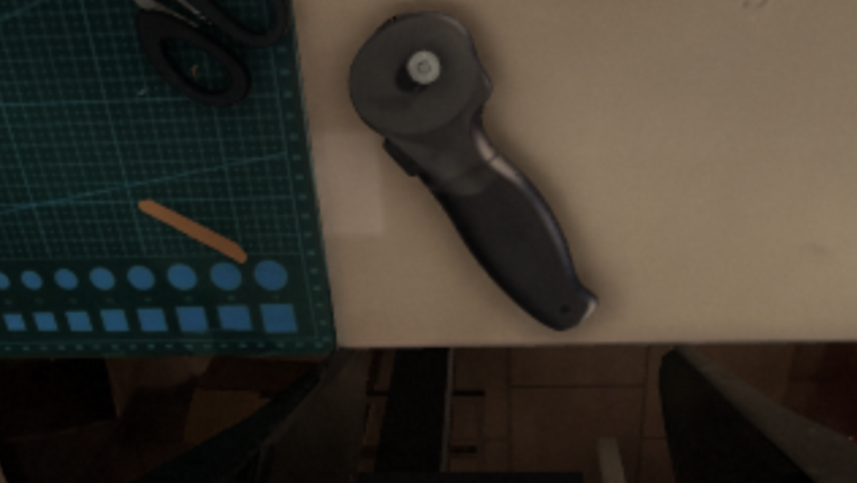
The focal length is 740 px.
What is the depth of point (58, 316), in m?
0.390
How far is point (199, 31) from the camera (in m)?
0.316
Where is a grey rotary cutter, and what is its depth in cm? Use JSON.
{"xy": [397, 85], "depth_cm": 31.1}
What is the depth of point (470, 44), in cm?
30.8
